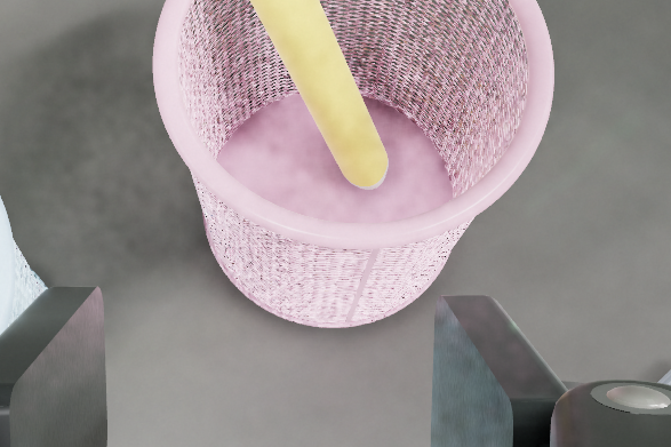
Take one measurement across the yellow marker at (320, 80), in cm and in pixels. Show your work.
True span: about 1.5 cm
Opposite edges: (299, 92), (348, 66)
Span in the image = sqrt((348 - 299)^2 + (92 - 66)^2) = 55 px
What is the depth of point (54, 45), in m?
0.323
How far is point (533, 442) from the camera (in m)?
0.072
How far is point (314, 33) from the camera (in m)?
0.233
